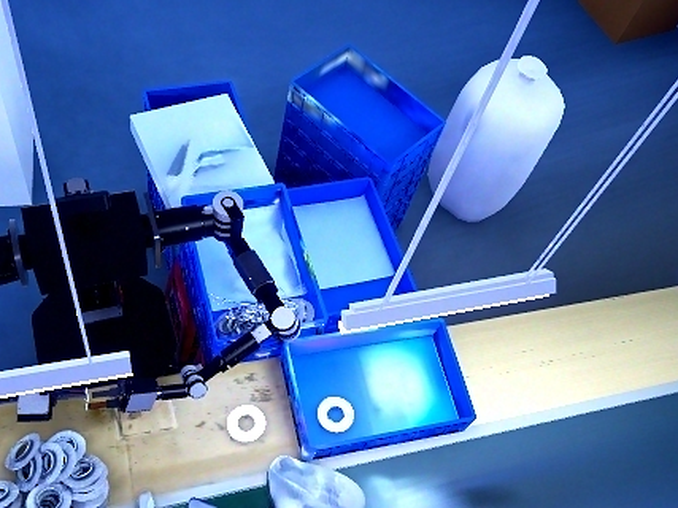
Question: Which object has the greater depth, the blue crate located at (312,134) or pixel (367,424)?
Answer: the blue crate located at (312,134)

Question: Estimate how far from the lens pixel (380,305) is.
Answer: 145 cm

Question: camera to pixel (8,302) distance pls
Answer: 336 cm

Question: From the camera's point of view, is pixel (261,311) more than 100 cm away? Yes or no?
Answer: yes

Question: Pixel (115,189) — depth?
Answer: 378 cm

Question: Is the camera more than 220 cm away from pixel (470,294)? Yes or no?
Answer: no

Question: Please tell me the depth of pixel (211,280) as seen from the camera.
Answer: 270 cm

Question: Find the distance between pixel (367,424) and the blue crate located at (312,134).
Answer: 140 cm

